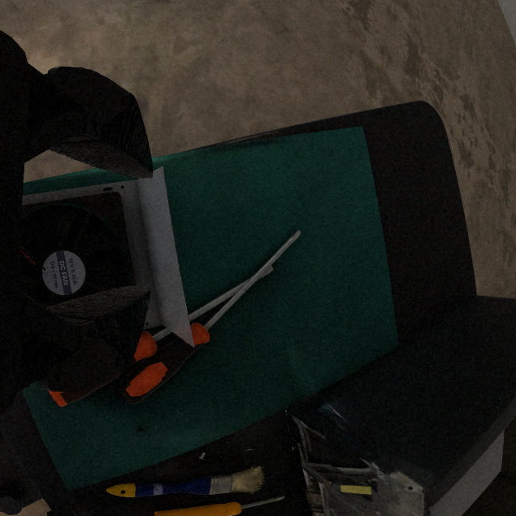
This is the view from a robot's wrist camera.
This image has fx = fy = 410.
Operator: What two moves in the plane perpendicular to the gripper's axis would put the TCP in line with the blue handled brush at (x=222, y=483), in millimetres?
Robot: In the gripper's own frame, pointing the fingers straight at the blue handled brush at (x=222, y=483) calls for a shift of 11 mm to the left and 282 mm down.
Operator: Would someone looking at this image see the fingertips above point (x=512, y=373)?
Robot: Yes.
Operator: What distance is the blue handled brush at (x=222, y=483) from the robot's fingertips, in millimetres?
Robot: Distance is 344 mm.
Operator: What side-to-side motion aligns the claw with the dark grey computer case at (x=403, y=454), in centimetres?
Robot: My estimate is 17.3 cm to the right.
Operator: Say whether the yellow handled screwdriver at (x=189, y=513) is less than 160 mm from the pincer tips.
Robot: no
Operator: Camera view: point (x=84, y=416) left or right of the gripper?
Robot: From what I can see, left.
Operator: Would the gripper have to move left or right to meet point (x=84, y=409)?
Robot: left
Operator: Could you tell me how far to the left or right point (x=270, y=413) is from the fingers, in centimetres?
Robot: Roughly 3.6 cm to the right.
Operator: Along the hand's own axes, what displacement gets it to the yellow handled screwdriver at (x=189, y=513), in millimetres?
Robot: The gripper should go 42 mm to the left, 313 mm down and 166 mm forward.
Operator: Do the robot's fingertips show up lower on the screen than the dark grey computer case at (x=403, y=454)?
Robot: No.
